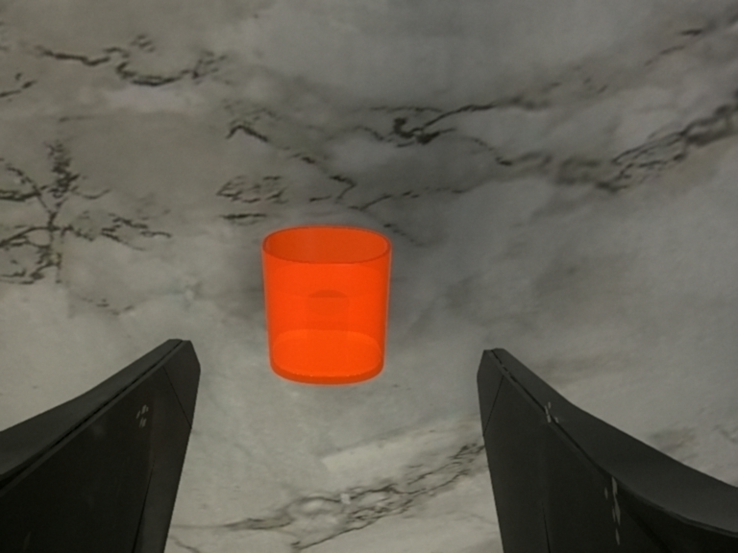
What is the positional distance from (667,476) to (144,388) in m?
0.079

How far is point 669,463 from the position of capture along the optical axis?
82 millimetres

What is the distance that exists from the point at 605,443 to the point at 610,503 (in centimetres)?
1.5

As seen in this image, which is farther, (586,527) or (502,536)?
(502,536)

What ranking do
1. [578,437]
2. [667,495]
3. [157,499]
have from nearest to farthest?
[667,495], [578,437], [157,499]

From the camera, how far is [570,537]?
0.088 m

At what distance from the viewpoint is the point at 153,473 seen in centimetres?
11.5

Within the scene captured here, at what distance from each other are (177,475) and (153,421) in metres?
0.020

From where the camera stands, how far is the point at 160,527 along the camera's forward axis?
119 mm

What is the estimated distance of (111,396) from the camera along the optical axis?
0.100 m

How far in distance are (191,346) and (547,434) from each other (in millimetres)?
76

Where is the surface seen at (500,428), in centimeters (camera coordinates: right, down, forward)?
(2.5, 2.9, 12.5)

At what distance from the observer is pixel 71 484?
0.277ft

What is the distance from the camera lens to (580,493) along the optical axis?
0.274 ft

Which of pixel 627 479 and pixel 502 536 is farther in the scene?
pixel 502 536

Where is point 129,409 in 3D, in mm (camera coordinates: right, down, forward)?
(-37, 21, 103)

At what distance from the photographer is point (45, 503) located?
0.078 meters

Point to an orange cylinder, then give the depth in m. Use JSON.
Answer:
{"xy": [337, 306], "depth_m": 0.137}
